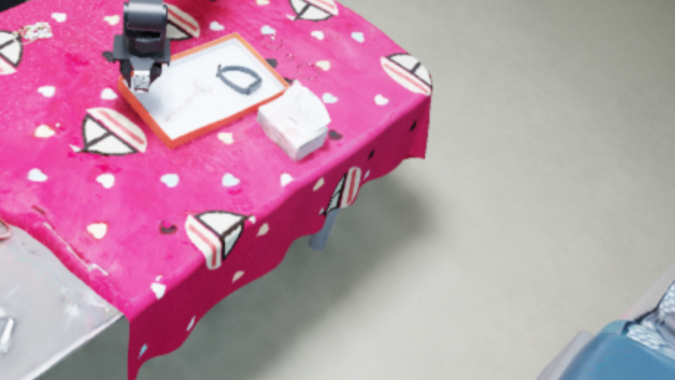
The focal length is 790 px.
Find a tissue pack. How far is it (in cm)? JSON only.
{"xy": [286, 125], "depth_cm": 152.9}
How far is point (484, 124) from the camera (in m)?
2.77
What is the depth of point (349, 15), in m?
1.90
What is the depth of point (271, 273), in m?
2.17
